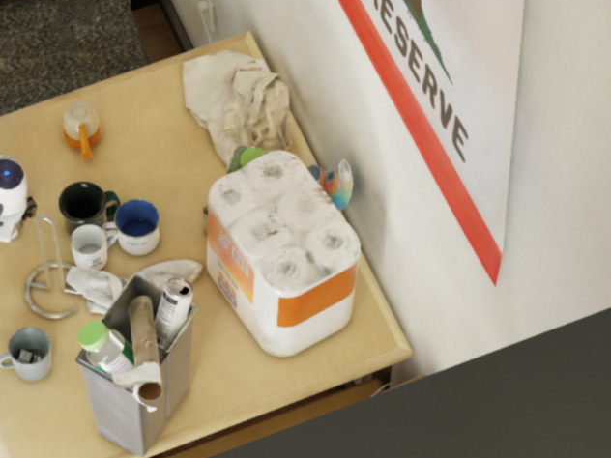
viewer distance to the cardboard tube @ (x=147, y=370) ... 13.1 feet
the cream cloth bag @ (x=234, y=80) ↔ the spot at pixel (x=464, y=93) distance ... 4.0 feet
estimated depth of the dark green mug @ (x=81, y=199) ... 15.2 feet
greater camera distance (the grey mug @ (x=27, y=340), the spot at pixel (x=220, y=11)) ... the spot at pixel (x=220, y=11)
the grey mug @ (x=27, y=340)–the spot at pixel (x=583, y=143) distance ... 5.5 feet
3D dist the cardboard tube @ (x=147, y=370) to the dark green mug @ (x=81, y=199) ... 2.4 feet
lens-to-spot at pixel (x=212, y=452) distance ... 14.7 feet
